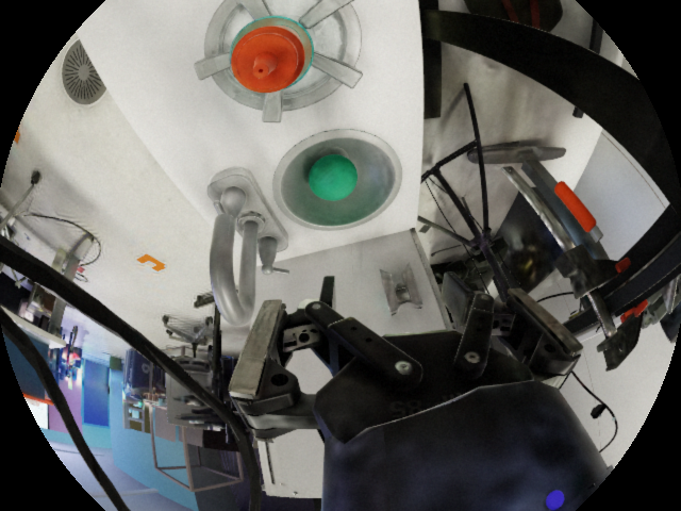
1. Estimate the distance from the fingertips to the faucet handle near (x=234, y=205).
It measures 176 millimetres.
2. Is the surface at (x=275, y=224) located on the left relative to the gripper in this image? Return a boolean.
true
3. In the direction the fingers point, how far is the surface at (x=371, y=33) ahead of the jaws?
43 millimetres from the fingertips.
4. How much reach is still needed along the approach axis to get level with the surface at (x=404, y=104)?
I'd say 94 millimetres.
5. To aim at the surface at (x=404, y=104), where should the TCP go, across and up or down?
The move is 31 millimetres right and 152 millimetres up.
